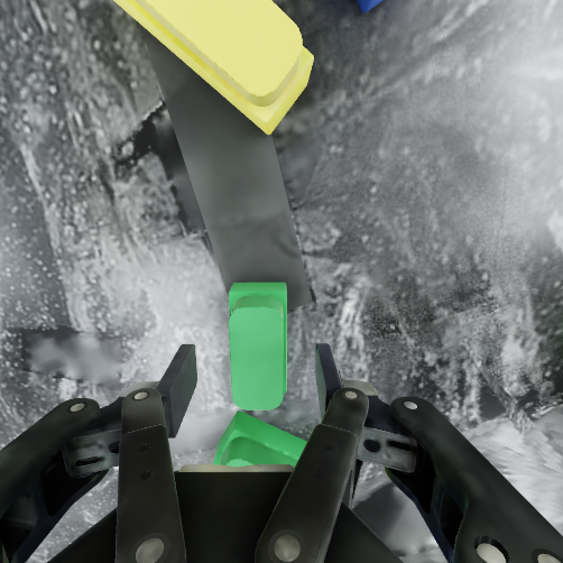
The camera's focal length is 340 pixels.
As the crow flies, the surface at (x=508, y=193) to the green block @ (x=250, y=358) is 6.5 inches.
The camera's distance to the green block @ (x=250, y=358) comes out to 6.8 inches.
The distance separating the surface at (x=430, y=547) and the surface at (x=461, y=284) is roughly 8.2 inches.
